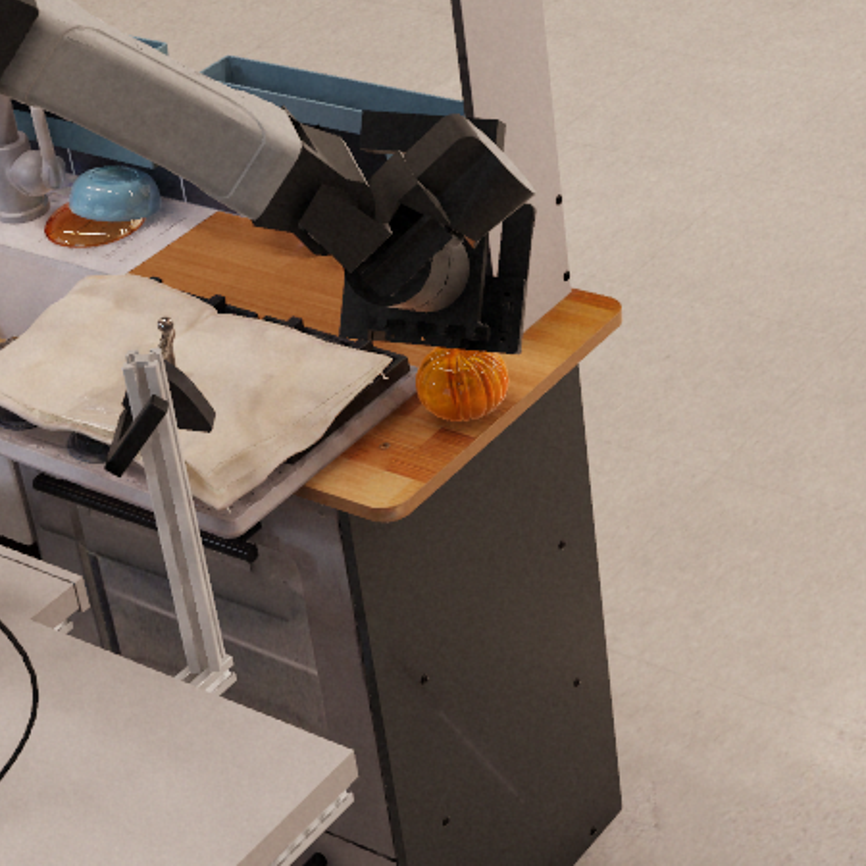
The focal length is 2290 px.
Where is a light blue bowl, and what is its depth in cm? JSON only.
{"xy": [126, 189], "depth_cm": 191.9}
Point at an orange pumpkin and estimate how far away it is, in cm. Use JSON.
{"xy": [460, 397], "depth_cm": 158.7}
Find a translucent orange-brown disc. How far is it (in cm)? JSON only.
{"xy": [62, 233], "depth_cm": 191.9}
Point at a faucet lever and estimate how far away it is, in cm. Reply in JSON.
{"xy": [54, 170], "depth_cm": 193.3}
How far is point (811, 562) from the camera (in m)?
2.292
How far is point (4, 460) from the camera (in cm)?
178.7
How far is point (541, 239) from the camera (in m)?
1.698
